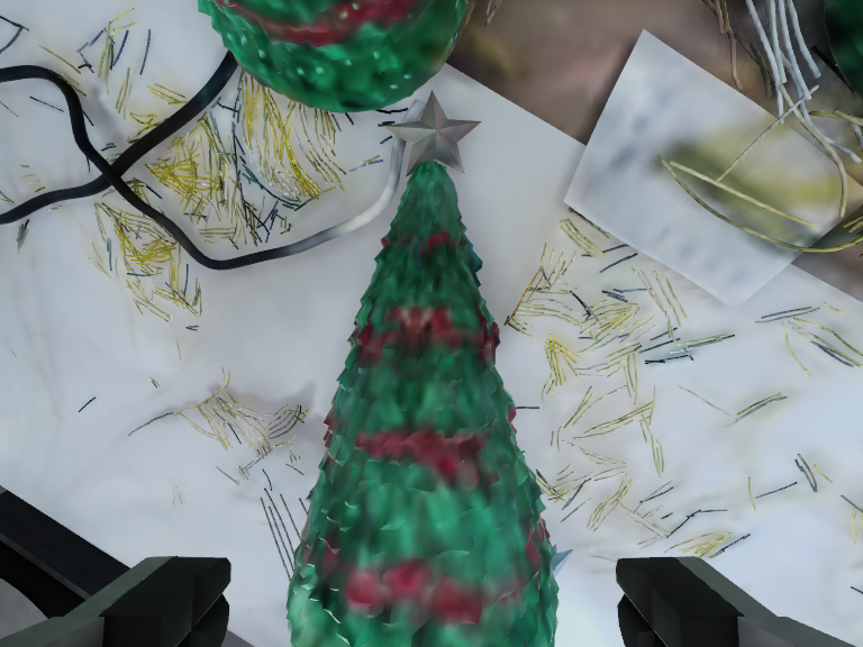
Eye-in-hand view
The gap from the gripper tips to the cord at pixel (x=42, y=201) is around 249 millimetres.
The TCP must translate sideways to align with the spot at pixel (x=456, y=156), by 11 millimetres to the right.
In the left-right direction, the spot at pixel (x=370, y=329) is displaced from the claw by 20 millimetres to the left.
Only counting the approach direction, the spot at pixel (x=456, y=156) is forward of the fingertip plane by 52 millimetres.
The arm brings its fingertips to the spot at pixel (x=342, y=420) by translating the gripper 29 millimetres to the left, 25 millimetres up and 43 millimetres forward.
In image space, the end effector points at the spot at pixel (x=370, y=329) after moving up.
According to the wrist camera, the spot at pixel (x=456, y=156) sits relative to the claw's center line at 124 millimetres up.
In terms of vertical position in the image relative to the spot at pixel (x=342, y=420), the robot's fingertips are further down.
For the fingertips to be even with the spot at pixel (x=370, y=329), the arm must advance 43 millimetres.
